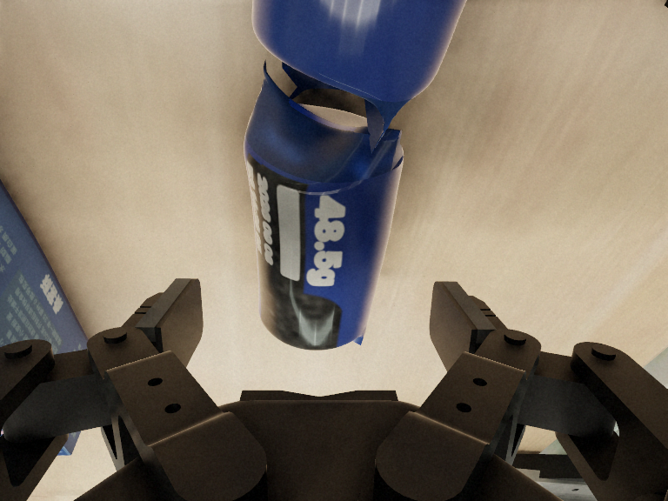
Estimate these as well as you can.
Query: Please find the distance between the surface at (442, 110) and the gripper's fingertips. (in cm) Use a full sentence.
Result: The surface at (442, 110) sits 7.7 centimeters from the gripper's fingertips.
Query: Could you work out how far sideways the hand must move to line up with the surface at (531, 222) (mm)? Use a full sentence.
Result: The lateral shift required before the jaws line up with the surface at (531, 222) is 89 millimeters to the right.
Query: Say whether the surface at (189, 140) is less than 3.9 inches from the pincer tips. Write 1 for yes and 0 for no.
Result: 1
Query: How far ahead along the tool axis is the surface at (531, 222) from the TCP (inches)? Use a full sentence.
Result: The approach depth from the fingertips to the surface at (531, 222) is about 1.2 inches.
